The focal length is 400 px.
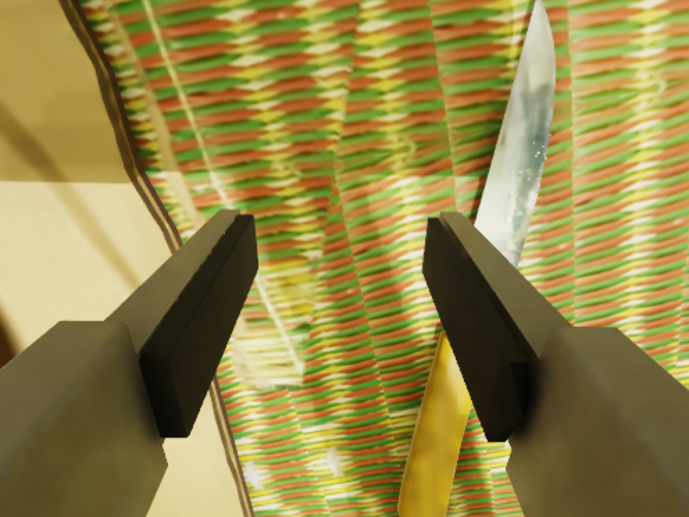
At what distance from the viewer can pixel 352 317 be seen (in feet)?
0.49

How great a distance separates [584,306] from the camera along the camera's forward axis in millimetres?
147

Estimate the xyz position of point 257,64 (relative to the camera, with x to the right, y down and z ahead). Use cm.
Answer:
(-2.6, -5.8, 12.2)

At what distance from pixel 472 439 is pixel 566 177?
11.1cm

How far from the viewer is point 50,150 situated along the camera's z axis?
0.397 ft

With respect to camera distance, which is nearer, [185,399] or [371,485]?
[185,399]

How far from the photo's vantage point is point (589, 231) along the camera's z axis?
0.452ft

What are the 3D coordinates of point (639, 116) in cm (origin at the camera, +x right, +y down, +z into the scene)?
(9.1, -4.3, 12.6)

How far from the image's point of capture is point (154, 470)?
43 mm

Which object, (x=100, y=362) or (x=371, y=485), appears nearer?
(x=100, y=362)

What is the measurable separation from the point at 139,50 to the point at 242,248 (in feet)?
0.29

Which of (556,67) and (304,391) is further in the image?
(304,391)

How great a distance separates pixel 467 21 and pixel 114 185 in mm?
117

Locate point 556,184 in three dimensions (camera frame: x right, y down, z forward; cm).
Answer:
(7.0, -2.4, 13.3)

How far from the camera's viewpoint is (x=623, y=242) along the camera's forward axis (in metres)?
0.14

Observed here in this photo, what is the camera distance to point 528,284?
54 mm

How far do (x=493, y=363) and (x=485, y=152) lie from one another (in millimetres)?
101

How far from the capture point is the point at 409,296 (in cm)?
14.6

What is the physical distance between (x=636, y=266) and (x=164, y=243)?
0.536 feet

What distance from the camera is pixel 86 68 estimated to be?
0.11 metres

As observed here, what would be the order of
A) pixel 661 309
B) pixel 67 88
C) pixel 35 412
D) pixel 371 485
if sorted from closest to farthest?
1. pixel 35 412
2. pixel 67 88
3. pixel 661 309
4. pixel 371 485

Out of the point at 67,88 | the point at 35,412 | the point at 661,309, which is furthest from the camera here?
the point at 661,309

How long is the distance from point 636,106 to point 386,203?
8.1cm
